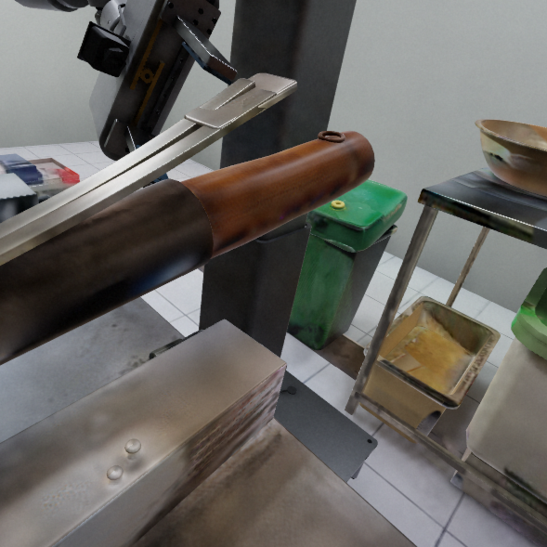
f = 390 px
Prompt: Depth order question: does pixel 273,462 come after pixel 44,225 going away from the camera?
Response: Yes.

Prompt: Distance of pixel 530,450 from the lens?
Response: 106.5 centimeters.

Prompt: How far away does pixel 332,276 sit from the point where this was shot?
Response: 150.3 centimeters.

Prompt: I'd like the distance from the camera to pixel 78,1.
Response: 46.7 centimeters.

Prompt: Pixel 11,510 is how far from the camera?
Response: 18.4 centimeters.

